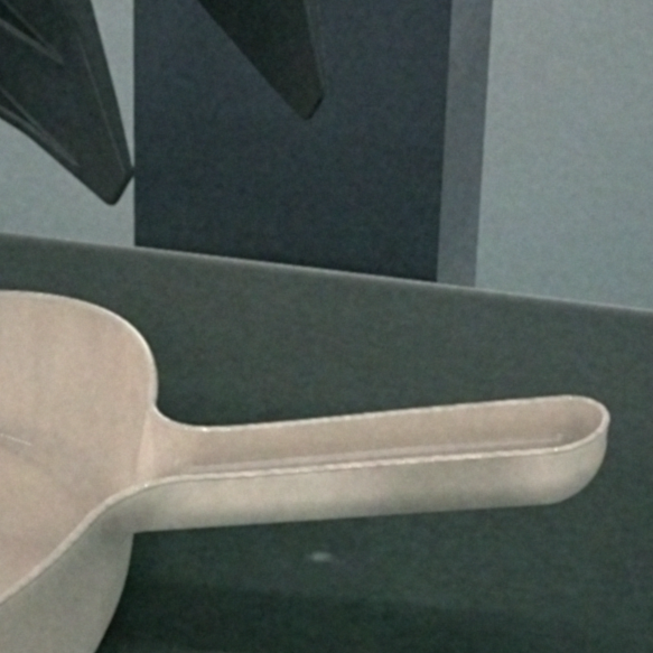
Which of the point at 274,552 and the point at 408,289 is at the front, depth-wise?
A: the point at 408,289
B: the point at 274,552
B: the point at 274,552
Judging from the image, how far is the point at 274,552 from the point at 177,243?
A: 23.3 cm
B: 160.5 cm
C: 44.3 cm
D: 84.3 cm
C: 44.3 cm
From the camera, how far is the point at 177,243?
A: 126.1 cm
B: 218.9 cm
A: 126.1 cm
